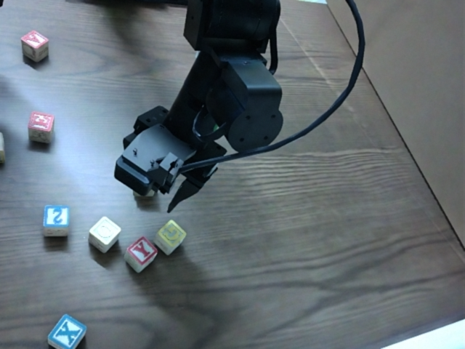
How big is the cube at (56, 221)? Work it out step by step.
Physical size ≈ 4.0 cm
Edges: (56, 205), (56, 236)
Size in the image = 236 - 205 = 31 px
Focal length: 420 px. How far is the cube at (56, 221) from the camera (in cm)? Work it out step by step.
Distance = focal length * physical size / size in the image = 420 * 4.0 / 31 = 54.2 cm
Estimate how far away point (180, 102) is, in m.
0.449
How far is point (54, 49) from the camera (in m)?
0.706
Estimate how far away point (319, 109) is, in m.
0.867
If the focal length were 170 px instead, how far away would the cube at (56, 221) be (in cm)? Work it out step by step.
Distance = focal length * physical size / size in the image = 170 * 4.0 / 31 = 21.9 cm
